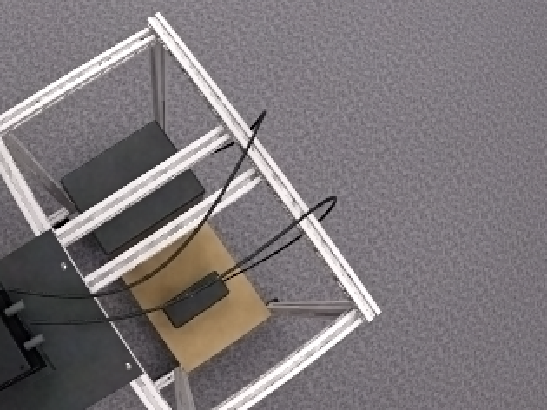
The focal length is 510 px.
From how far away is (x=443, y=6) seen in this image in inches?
58.65

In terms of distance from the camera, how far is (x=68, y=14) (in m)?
1.241

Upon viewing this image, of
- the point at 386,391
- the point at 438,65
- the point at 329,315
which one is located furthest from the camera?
the point at 438,65

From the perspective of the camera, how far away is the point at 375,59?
1394 millimetres

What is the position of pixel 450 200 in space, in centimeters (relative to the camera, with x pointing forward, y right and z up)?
(135.5, 48.9, 0.0)

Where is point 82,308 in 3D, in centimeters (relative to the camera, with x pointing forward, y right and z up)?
(51.8, -20.1, -11.6)

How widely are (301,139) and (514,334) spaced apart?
82.4 centimetres

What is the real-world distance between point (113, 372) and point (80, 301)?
86 millimetres

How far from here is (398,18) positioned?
1.442 m

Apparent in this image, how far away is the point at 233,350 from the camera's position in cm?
117.0

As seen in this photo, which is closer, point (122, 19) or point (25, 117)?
point (25, 117)

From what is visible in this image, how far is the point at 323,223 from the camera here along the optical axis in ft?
4.169

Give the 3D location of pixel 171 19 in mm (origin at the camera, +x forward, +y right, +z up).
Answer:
(1296, -270, 501)

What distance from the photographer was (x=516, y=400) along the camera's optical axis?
1291 mm

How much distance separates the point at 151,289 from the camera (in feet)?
3.519

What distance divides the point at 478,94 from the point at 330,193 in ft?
1.911

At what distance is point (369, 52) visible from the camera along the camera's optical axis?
4.575 feet

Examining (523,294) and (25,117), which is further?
(523,294)

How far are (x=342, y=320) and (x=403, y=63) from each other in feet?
3.339

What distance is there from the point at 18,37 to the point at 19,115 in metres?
0.815

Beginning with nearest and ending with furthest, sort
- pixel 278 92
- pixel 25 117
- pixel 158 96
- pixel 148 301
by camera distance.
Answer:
1. pixel 25 117
2. pixel 158 96
3. pixel 148 301
4. pixel 278 92

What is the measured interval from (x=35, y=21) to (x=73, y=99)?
27.3 centimetres

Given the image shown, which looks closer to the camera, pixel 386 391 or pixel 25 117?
pixel 25 117
